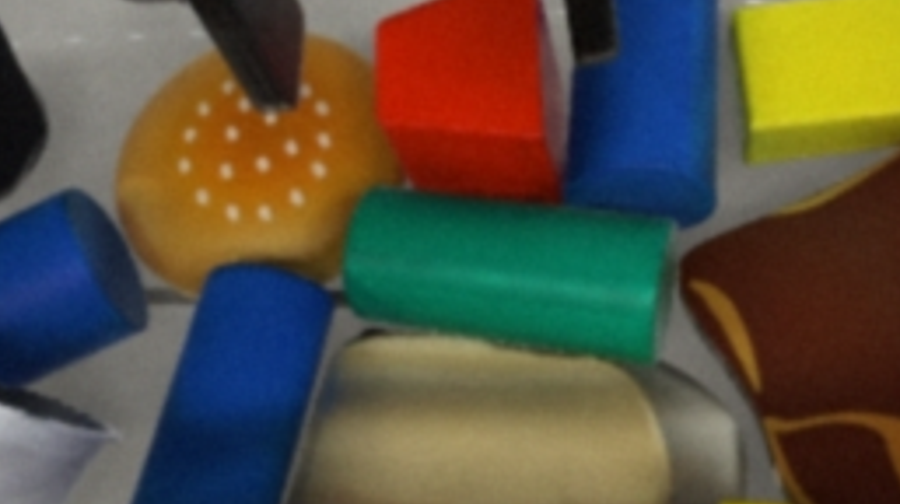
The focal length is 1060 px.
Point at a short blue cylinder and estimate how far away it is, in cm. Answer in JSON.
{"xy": [43, 306], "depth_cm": 21.3}
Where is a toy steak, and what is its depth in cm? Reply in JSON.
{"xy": [866, 407], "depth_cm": 18.7}
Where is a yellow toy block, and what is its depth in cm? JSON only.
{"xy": [863, 50], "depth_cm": 20.8}
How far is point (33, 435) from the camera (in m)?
0.19
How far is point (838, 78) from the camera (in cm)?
20.6
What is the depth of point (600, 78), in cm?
20.6
